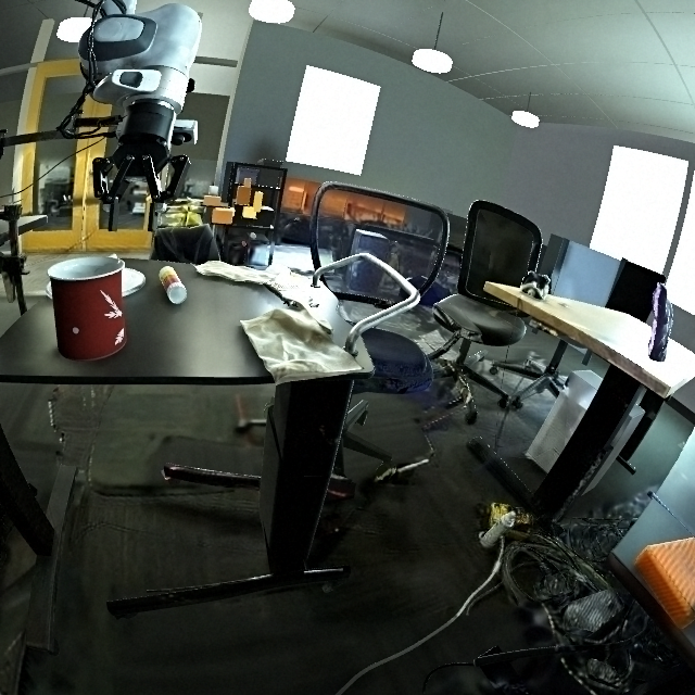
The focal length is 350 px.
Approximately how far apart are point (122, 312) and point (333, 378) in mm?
263

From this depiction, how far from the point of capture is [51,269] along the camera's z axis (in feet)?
0.90

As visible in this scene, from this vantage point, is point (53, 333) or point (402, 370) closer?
point (53, 333)

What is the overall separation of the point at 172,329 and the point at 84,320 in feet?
0.44

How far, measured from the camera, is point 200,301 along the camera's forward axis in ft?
1.69

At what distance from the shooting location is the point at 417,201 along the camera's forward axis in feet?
3.95

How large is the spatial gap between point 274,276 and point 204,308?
0.23 metres

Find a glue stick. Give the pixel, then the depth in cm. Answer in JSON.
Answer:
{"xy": [176, 287], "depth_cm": 47.6}

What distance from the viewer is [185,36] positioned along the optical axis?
0.972ft

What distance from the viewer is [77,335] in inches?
11.29

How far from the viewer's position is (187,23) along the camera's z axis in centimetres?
28.9

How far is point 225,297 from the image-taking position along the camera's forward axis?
55.2 centimetres

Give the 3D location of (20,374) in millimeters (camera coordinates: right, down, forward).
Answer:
(-347, 28, 248)

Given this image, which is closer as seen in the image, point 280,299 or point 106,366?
point 106,366

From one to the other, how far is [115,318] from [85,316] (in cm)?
4.0

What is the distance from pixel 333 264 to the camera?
0.68m

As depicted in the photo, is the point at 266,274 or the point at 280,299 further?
the point at 266,274

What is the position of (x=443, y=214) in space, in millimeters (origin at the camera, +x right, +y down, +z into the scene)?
(366, -507, 1214)
